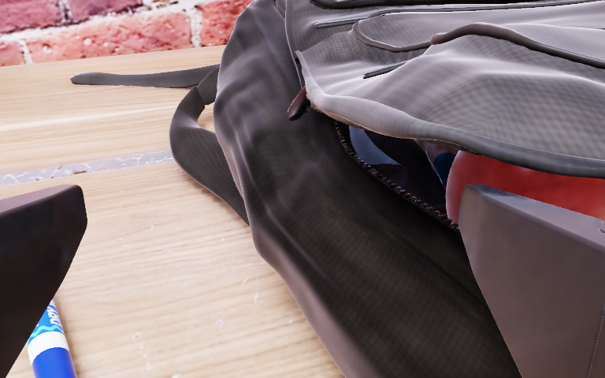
Which way is pixel 334,54, left or right of the gripper jaws? Answer in JSON.
=> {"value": "right"}
Give me the side offset to pixel 220,87, measured from the fingertips. [cm] Answer in JSON. Count right as positive.
=> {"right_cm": -4.5}
How far are the pincers' tips from pixel 249,258? [cm] Answer in JSON.
=> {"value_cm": 22.4}
In the gripper's camera frame: up or down to point at pixel 334,54? Answer in JSON.
=> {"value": "up"}
